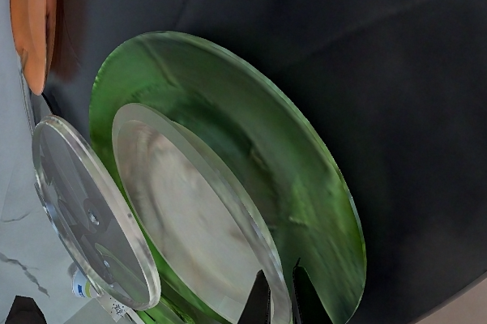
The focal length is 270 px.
<question>Could you estimate how far the glass lid located at [91, 206] is from the fingertips of the gripper?</question>
<answer>7.4 inches.</answer>
<question>Along the tool's pointing axis, how far past the tip is the orange plate located at [37, 23]?</question>
<answer>7.4 inches.</answer>
<question>On which side, left or right, of the fingers is the orange plate located at [37, 23]?</question>
<answer>Left.</answer>
